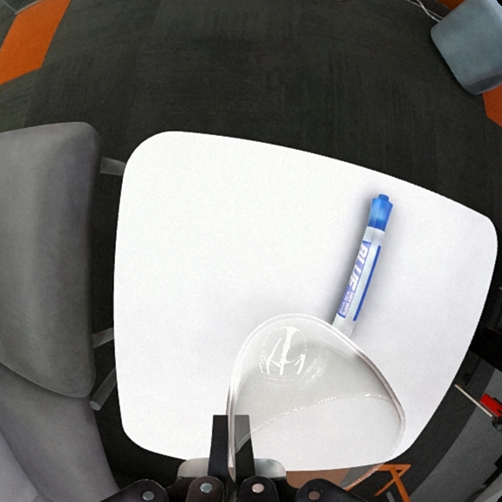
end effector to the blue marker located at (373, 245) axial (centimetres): 8
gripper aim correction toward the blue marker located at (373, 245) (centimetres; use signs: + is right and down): [11, -8]
